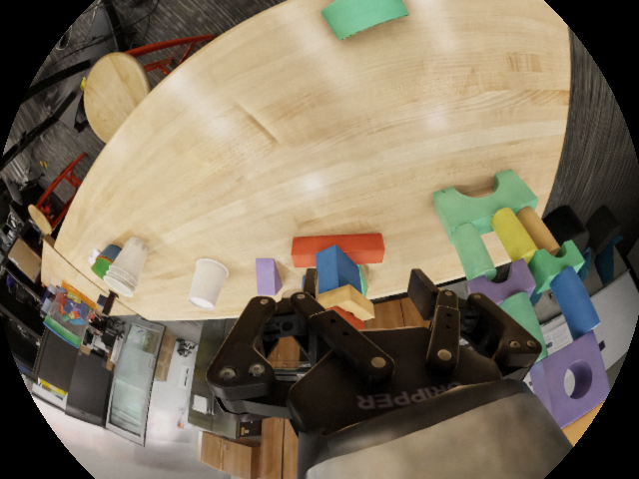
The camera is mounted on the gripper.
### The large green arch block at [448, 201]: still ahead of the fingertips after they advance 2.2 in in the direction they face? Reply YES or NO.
YES

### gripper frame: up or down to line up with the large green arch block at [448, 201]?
up

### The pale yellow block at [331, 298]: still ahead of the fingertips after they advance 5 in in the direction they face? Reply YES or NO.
NO

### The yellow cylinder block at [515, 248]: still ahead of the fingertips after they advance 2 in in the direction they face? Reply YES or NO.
NO

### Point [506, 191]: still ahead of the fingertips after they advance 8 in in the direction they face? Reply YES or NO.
NO

